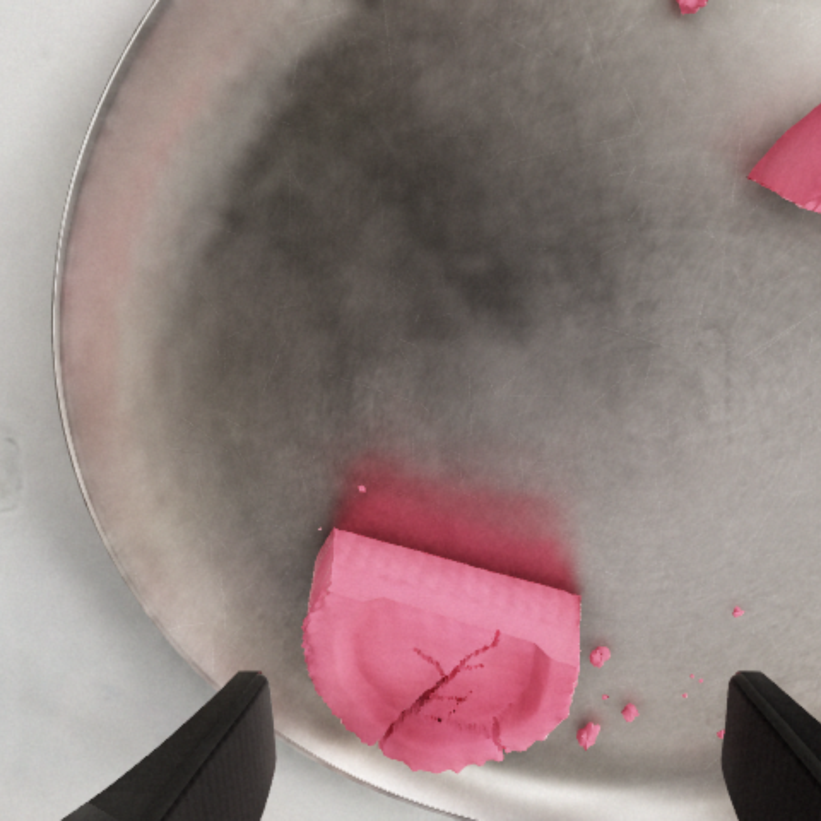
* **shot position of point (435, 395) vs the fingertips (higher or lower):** higher
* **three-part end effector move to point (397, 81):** left: 0.019 m, up: 0.118 m and forward: 0.031 m
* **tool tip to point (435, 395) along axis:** 0.046 m
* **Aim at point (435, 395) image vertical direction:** up
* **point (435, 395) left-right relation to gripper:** left
